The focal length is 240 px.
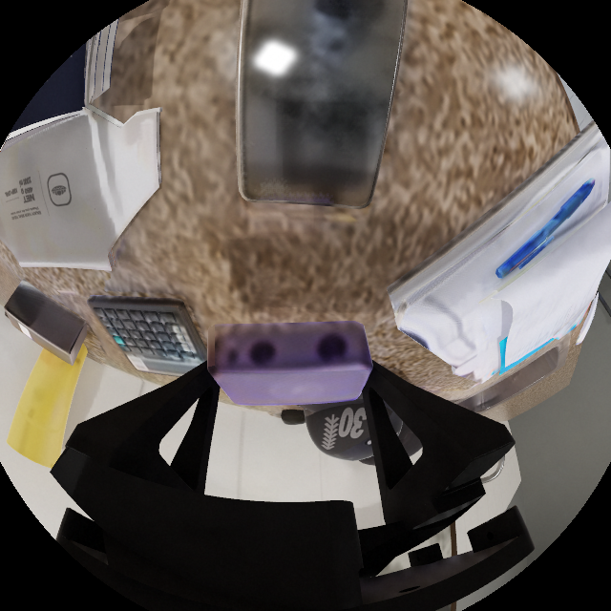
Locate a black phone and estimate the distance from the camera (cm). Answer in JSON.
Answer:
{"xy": [307, 55], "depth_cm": 6.4}

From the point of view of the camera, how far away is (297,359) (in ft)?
0.305

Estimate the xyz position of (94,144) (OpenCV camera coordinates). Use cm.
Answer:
(-13.3, -10.2, 8.1)

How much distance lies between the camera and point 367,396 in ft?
0.340

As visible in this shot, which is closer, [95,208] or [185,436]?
[185,436]

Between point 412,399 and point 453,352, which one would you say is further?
point 453,352

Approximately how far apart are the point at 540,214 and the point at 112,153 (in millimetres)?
307

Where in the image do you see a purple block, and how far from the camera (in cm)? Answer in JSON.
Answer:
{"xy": [296, 349], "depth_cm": 9.5}

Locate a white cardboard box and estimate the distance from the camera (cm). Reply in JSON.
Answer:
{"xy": [158, 151], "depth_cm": 9.9}

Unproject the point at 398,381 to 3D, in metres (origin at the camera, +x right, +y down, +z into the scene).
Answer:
(0.035, 0.028, 0.081)

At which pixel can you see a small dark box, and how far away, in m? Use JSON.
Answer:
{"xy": [49, 333], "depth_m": 0.166}

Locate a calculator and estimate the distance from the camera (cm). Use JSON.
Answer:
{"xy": [164, 323], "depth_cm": 20.1}

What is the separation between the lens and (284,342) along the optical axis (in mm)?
98

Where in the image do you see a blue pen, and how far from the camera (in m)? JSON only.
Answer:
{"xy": [523, 257], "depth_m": 0.129}

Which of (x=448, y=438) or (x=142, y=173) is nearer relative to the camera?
(x=448, y=438)

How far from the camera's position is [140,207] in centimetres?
12.2

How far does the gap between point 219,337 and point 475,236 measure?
181 millimetres

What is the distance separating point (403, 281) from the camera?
0.178 m

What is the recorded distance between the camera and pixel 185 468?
73mm

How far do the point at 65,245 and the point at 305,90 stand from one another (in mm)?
222

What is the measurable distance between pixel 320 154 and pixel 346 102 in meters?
0.031

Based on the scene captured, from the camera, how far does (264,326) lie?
0.102 metres

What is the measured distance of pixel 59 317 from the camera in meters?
0.185
